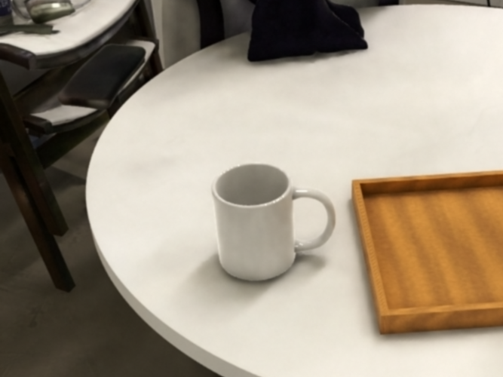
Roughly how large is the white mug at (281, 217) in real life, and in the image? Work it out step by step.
Physical size ≈ 12.3 cm
Opposite edges: (215, 225), (335, 211)
Apparent size = √((335 − 215)² + (225 − 211)²) = 121 px
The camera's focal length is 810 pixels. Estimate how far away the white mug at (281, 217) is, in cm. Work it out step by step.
Depth = focal length × physical size ÷ apparent size = 810 × 12.3 ÷ 121 = 82.3 cm
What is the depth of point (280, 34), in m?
1.209
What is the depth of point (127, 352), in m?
1.806
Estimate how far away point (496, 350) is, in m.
0.757
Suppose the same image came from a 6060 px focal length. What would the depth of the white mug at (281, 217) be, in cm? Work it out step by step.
Depth = focal length × physical size ÷ apparent size = 6060 × 12.3 ÷ 121 = 616.0 cm
